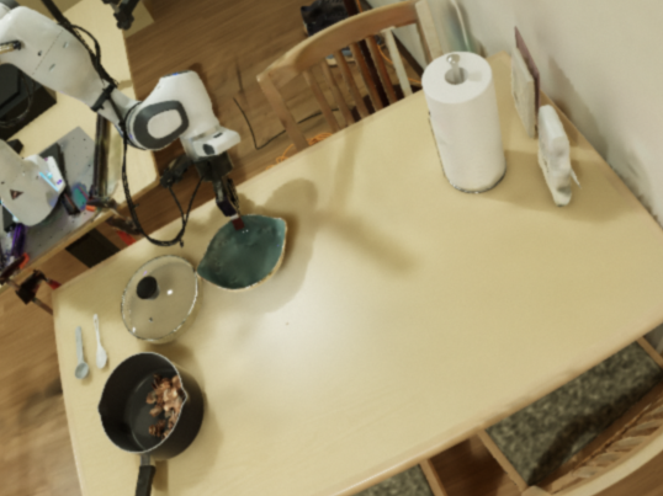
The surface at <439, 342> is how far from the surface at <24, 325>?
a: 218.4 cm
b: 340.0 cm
a
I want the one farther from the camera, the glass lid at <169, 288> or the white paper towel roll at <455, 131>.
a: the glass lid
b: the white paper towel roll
a
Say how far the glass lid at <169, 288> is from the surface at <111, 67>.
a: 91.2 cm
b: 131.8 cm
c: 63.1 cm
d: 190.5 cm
a
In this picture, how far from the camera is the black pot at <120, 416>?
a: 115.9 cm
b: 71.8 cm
a
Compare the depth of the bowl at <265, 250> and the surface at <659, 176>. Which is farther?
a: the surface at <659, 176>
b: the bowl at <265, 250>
b
